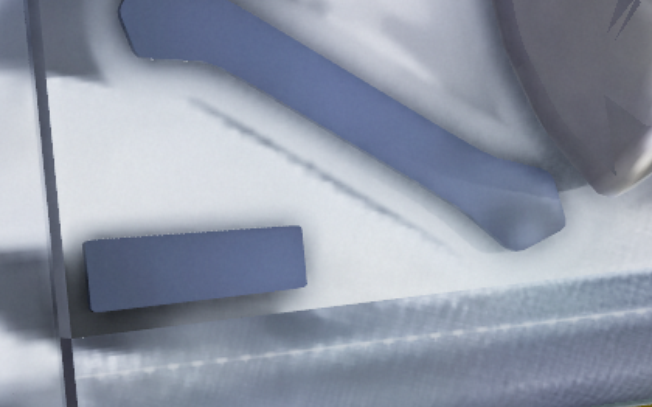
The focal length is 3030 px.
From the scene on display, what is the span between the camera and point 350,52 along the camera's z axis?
48.31 inches

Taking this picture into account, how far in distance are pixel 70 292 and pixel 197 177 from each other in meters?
0.069

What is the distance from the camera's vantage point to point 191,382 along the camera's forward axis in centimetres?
120.7

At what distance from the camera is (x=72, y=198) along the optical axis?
1.195m

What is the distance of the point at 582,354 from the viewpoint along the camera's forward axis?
1251mm

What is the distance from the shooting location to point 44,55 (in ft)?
3.916

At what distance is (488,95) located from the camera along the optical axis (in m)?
1.242

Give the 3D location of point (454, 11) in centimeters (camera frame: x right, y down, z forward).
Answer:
(5.2, -7.8, 123.9)

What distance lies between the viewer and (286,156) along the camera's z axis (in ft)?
4.000

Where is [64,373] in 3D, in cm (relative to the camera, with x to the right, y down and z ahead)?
(-10.5, 6.8, 121.6)

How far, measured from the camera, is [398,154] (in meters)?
1.225

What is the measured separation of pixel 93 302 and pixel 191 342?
1.76 inches

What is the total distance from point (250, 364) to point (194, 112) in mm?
103
